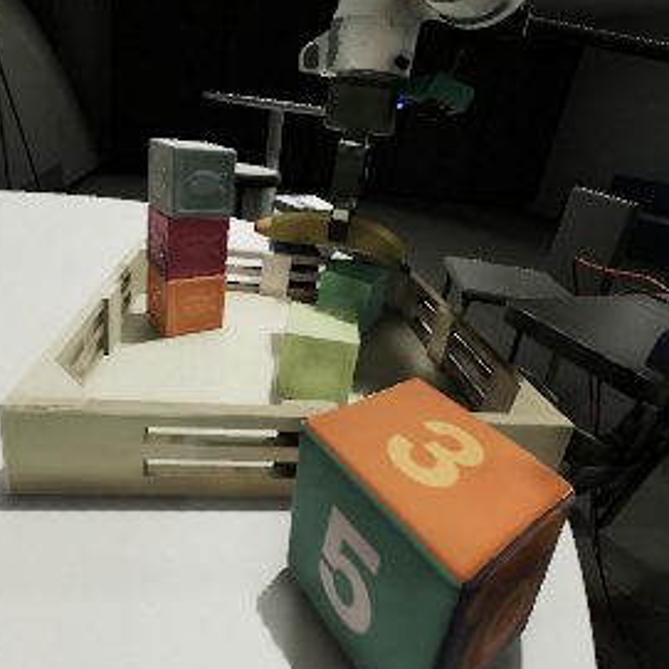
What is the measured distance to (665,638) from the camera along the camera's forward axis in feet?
3.641

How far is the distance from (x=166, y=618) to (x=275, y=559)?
5.1 cm

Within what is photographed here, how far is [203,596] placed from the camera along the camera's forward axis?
201 millimetres

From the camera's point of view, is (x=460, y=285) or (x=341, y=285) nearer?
(x=341, y=285)

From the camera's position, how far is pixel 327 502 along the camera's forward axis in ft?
0.579

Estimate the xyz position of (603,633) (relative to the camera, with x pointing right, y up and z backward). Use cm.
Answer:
(53.9, -58.4, -108.7)

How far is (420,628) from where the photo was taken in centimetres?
15.2

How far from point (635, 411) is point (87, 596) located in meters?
0.407

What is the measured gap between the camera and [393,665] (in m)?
0.167

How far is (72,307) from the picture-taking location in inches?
15.24

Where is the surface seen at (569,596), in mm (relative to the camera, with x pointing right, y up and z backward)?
(106, -115, -241)

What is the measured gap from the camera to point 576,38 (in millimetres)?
615

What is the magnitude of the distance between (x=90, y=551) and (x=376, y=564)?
13.3cm

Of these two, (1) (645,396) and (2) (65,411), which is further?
(1) (645,396)

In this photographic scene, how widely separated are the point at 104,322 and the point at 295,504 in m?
0.209

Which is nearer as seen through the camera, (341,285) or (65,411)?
(65,411)

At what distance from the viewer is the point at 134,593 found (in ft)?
0.640
